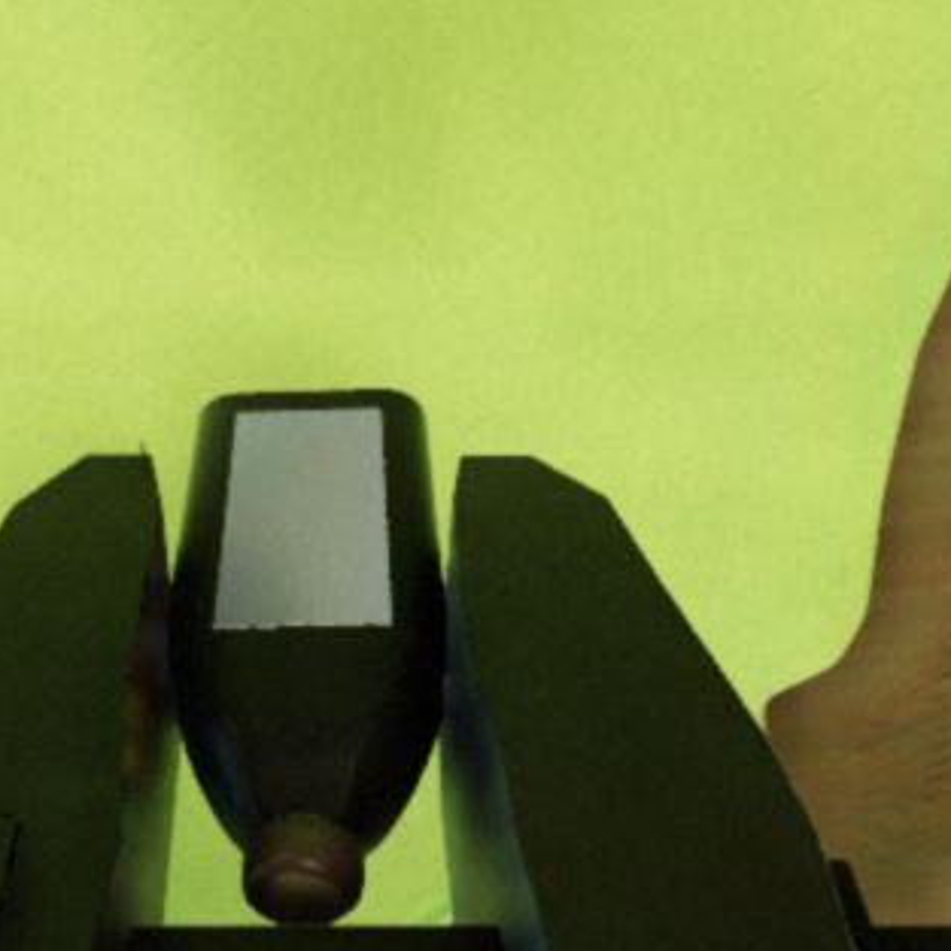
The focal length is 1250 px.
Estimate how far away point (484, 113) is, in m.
0.126
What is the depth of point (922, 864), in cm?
21.0
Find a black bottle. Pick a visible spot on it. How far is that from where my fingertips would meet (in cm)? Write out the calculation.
Where the fingertips would meet: pixel (309, 559), depth ≈ 10.6 cm
Black bottle: pixel (262, 639), depth ≈ 9.0 cm
Ahead = object depth − fingertip depth = 9.0 − 10.6 = -1.6 cm
Right of the fingertips ≈ -0.3 cm
Down from the fingertips ≈ 0.4 cm
Total distance = √(ahead² + right² + down²) = √((-1.6)² + (-0.3)² + 0.4²) = 1.7 cm
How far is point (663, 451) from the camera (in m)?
0.153
